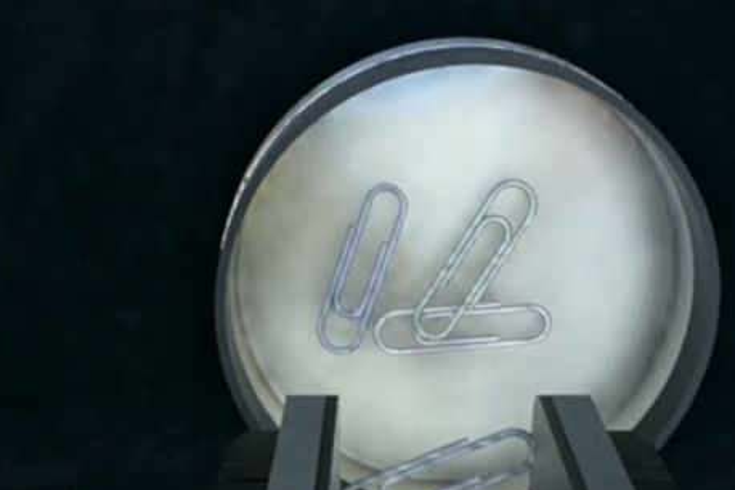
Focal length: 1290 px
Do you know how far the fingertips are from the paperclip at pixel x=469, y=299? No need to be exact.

About 4 centimeters straight-line.

